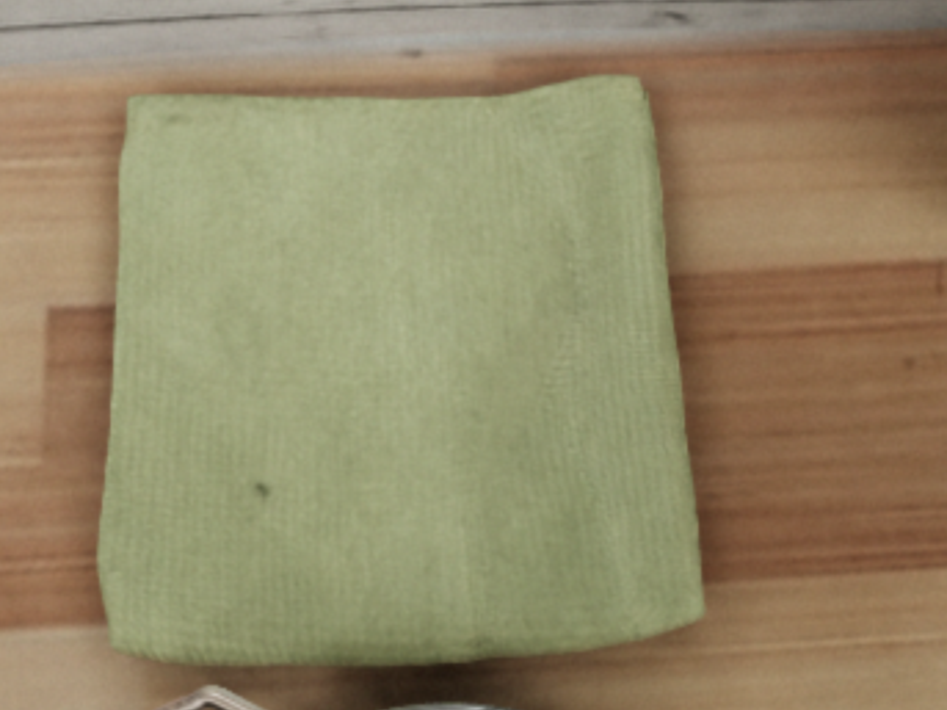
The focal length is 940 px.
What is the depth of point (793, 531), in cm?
18.0
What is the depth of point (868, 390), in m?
0.186
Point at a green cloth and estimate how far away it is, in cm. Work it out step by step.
Position in the image: (338, 448)
Edge pixels: (381, 100), (405, 665)
Apparent span = √((405 - 381)² + (665 - 100)²) = 566 px
True span ≈ 10.7 cm
Depth = focal length · true span / apparent span = 940 · 10.7 / 566 = 17.8 cm
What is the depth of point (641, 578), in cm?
16.9
